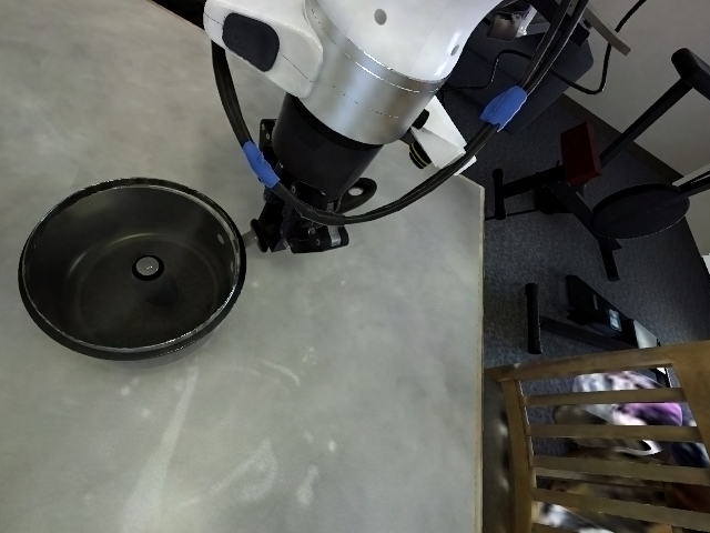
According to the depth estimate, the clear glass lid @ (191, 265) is 312 mm from the camera.
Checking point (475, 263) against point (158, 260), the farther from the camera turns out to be point (475, 263).
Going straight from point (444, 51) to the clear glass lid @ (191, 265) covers 266 mm.
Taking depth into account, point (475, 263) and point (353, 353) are 296 mm apart.
